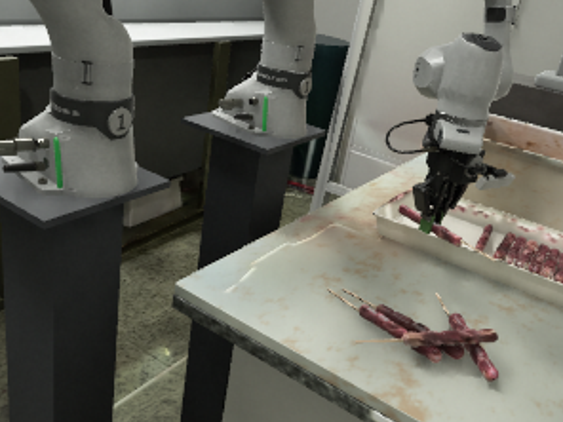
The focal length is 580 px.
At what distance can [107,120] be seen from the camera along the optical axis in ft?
2.645

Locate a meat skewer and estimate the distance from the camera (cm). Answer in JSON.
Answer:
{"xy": [480, 360], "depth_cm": 86.0}

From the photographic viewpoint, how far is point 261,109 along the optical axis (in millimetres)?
1231

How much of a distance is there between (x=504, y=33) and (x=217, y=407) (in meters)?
1.135

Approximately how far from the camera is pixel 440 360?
85.6 cm

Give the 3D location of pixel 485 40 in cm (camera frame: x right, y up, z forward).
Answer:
(33.3, 27.8, 95.2)

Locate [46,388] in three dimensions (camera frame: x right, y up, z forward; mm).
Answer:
(-400, -302, 969)

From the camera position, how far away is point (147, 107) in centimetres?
242.6

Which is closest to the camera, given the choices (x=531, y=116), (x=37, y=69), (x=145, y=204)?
(x=531, y=116)

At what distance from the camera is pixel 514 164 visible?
4.676ft

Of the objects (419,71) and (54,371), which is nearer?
(54,371)

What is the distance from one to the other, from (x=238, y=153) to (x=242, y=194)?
96 mm

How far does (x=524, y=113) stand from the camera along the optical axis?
170.5 cm

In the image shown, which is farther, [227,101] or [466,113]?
[227,101]

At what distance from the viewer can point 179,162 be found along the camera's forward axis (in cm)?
273.8

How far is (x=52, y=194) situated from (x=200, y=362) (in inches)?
33.01

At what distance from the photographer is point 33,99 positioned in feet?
6.403

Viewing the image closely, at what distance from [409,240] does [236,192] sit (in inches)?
15.50
